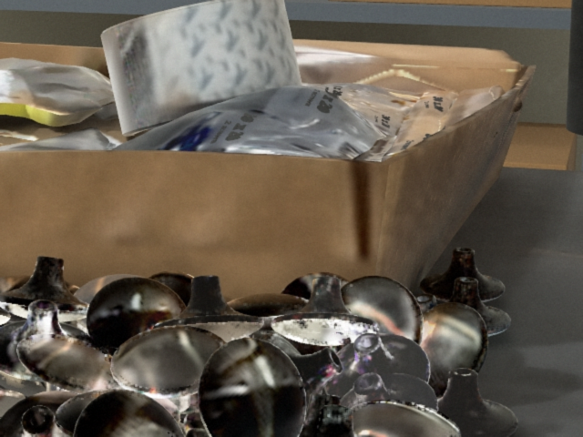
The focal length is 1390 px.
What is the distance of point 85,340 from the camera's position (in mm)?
384

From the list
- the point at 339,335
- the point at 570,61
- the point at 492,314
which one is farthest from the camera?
the point at 492,314

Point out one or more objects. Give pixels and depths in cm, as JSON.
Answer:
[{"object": "silver knob", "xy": [314, 318], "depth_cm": 37.4}]

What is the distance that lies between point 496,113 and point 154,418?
261 millimetres

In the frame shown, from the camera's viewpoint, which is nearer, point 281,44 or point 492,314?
point 492,314

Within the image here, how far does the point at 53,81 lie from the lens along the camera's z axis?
65.6 cm

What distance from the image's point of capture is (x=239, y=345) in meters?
0.334

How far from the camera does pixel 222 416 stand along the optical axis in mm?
325

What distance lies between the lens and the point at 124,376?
0.339 metres

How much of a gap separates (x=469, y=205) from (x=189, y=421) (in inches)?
10.58

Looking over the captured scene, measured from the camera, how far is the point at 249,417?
0.327 m

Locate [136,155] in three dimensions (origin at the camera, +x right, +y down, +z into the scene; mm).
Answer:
(-49, -20, 436)

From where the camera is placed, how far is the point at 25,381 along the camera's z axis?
383 mm

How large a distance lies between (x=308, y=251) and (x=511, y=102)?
18.1cm

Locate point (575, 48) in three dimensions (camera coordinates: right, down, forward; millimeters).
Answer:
(25, -15, 122)

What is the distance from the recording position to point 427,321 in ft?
1.346

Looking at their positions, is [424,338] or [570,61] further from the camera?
[424,338]

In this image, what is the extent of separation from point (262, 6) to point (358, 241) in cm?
19.8
